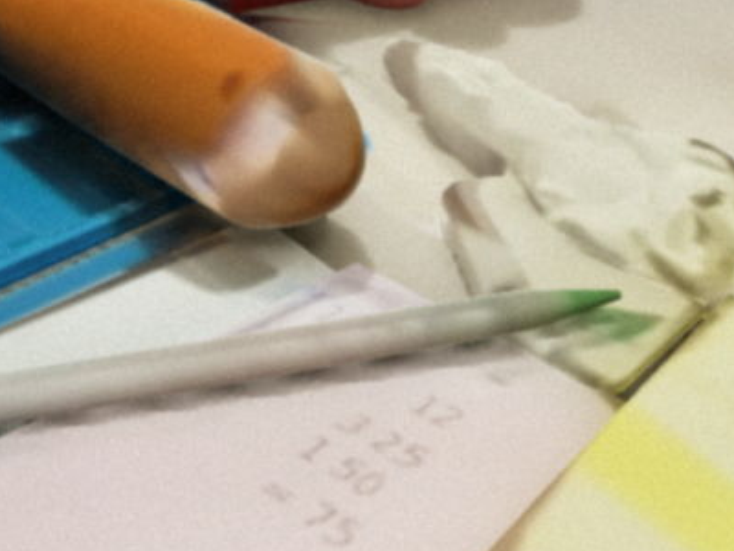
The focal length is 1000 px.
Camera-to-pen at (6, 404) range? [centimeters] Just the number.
14.8

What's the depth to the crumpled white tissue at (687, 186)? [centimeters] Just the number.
20.6

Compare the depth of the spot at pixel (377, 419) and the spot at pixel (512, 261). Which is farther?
spot at pixel (512, 261)

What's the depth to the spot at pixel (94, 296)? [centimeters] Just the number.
17.7

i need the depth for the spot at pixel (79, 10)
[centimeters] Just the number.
19.0

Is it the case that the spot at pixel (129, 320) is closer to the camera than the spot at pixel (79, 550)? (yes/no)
No

